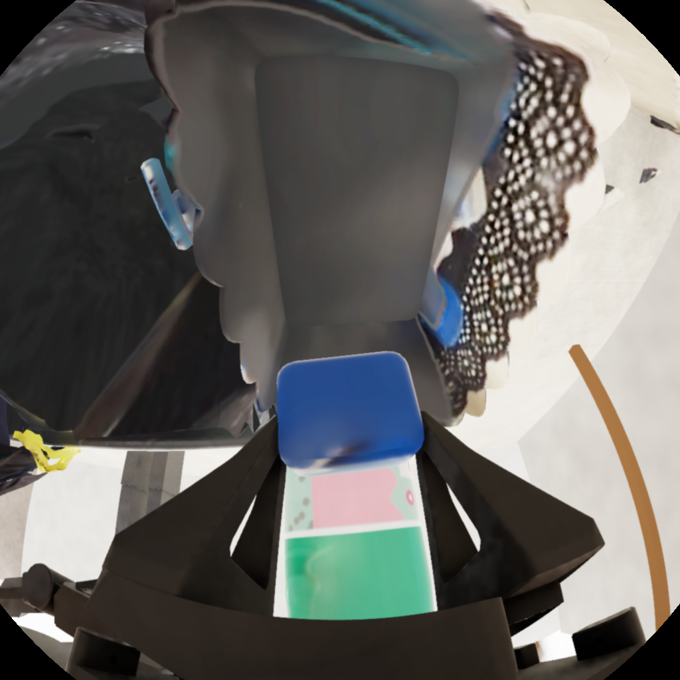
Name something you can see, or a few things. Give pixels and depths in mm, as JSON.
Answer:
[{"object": "blue soap bar", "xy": [329, 422], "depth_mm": 94}, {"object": "bright yellow cloth", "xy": [42, 463], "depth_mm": 240}]

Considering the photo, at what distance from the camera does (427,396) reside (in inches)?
6.65

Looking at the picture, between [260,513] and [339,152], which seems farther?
[339,152]

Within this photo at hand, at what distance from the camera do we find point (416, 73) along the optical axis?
3.31 inches

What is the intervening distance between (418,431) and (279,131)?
0.420 ft

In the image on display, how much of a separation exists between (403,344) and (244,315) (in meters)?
0.106

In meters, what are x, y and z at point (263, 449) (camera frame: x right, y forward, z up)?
(-0.022, 0.080, -0.032)

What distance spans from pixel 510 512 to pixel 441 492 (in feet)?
0.154

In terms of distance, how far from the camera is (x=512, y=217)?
92 millimetres

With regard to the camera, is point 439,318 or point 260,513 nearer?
point 260,513

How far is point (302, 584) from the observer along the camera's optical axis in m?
0.115

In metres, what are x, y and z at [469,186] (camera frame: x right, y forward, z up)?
(0.057, 0.109, 0.067)

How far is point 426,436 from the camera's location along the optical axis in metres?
0.092

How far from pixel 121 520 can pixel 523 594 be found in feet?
2.611

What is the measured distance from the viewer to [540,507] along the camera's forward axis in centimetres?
4.4

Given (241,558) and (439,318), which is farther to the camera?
(439,318)

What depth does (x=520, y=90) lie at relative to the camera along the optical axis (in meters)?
0.063

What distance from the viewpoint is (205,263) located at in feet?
0.269
